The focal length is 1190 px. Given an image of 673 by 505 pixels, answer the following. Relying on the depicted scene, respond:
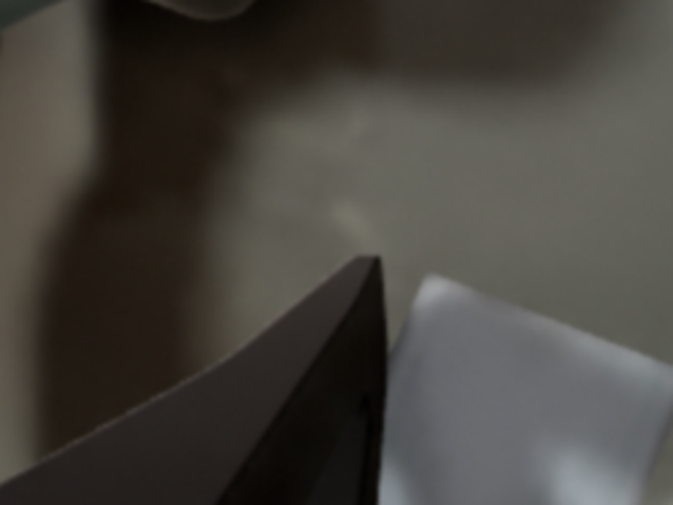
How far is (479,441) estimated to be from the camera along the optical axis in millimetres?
126

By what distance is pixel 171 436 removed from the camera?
0.255 ft

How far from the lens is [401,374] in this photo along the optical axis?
5.05 inches

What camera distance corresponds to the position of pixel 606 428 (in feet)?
0.405

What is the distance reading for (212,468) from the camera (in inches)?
2.85

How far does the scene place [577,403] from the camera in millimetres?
124

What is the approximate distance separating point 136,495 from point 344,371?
0.109ft

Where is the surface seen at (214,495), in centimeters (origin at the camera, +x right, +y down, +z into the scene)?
(-0.6, 1.3, 6.9)

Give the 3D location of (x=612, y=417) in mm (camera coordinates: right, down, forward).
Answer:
(29, 17, 124)

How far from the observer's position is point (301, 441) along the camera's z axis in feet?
0.283

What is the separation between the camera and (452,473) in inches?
4.97

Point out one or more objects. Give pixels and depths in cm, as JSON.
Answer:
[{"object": "white paper square", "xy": [514, 403], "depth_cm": 12.6}]
